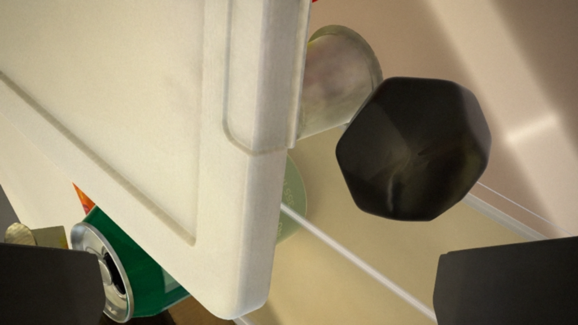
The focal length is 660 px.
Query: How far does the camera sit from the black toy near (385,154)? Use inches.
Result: 9.8
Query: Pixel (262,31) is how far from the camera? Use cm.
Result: 16.0
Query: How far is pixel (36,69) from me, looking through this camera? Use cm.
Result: 28.2
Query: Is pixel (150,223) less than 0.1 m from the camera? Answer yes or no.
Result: no
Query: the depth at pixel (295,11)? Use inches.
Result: 6.4
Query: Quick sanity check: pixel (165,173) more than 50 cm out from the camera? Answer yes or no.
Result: no
